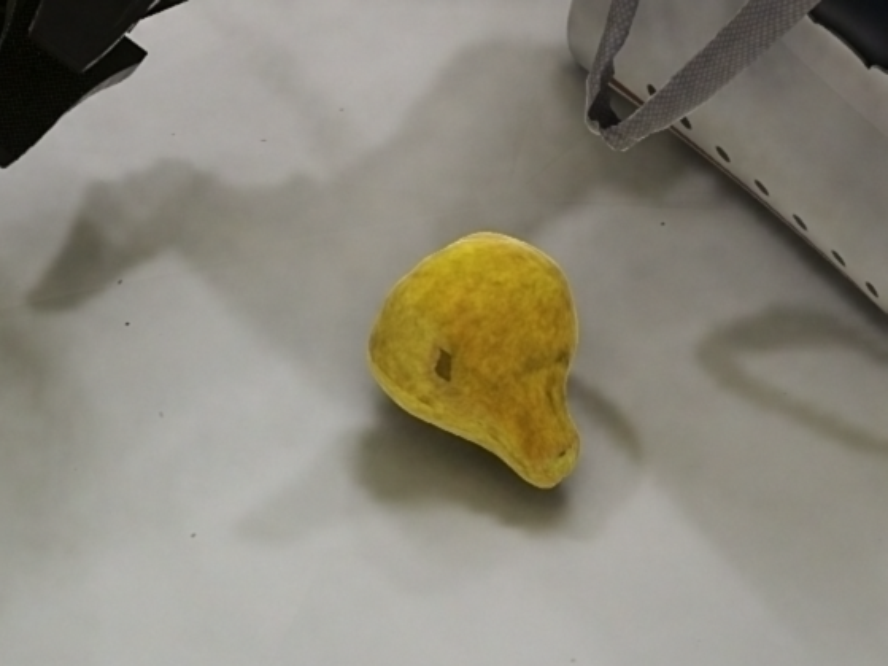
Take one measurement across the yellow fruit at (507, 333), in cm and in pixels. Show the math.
Physical size ≈ 7.0 cm
Edges: (451, 432), (551, 259)
Size in the image = √((551 − 451)² + (432 − 259)²) = 200 px
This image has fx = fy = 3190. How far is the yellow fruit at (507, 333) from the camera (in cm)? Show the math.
Depth = focal length × physical size ÷ size in the image = 3190 × 7.0 ÷ 200 = 111.7 cm
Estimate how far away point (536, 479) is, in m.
1.10
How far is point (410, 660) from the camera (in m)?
1.07
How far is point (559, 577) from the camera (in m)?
1.09
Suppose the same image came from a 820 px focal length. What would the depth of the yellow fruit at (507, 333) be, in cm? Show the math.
Depth = focal length × physical size ÷ size in the image = 820 × 7.0 ÷ 200 = 28.7 cm
